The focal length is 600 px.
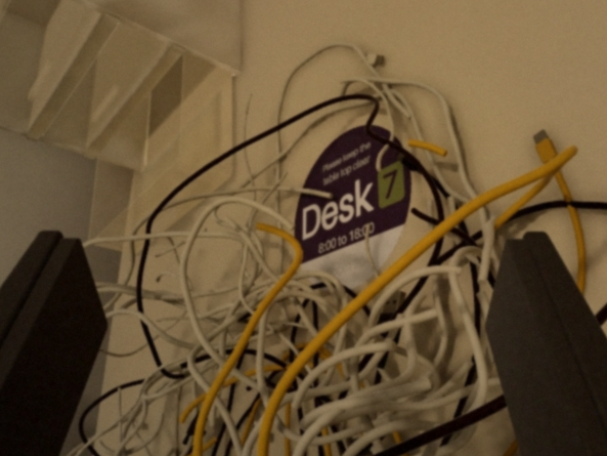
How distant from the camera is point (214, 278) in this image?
0.555 m

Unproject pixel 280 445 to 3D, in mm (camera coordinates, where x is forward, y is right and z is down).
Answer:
(422, -16, 153)

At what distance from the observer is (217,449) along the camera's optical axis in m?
0.464

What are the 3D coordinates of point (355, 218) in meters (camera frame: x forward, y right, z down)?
(0.415, 0.036, -0.006)

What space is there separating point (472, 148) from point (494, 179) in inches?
1.10

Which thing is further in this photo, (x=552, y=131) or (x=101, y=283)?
(x=101, y=283)

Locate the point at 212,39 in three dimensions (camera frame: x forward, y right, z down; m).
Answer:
(0.604, -0.091, -0.189)

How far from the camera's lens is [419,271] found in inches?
10.01

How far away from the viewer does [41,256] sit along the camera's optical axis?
0.098 meters

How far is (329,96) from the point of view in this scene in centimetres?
47.7

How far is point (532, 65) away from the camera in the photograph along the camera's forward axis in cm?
32.6

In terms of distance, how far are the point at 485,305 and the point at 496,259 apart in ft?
0.217

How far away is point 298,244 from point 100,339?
0.201m

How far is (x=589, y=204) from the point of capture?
27.4 centimetres

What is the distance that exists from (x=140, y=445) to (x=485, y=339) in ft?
0.898

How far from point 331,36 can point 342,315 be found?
1.168 ft

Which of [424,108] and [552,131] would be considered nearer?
[552,131]

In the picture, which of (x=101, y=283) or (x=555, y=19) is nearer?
(x=555, y=19)

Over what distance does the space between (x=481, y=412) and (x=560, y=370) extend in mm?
93

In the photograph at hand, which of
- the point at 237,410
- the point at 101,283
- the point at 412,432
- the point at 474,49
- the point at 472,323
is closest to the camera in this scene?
the point at 472,323

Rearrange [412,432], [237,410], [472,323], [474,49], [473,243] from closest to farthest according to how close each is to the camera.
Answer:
[472,323], [473,243], [412,432], [474,49], [237,410]

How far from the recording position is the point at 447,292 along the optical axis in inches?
13.22

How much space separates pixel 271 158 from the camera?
0.525 metres
